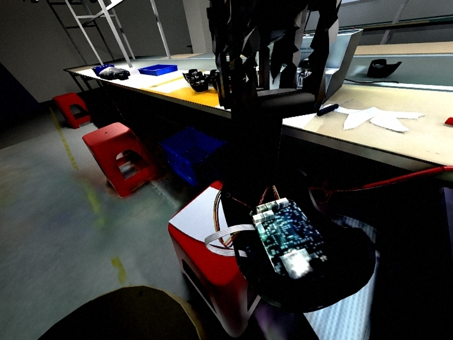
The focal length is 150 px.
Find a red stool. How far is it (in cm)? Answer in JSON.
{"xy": [110, 143], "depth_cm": 107.0}
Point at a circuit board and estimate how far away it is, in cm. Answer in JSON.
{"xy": [278, 225], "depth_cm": 9.8}
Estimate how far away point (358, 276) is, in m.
0.063
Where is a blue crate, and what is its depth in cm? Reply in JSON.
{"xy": [202, 150], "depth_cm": 159.4}
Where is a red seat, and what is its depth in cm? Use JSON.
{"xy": [218, 271], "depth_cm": 39.8}
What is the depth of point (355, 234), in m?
0.077
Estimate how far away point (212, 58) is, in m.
1.584
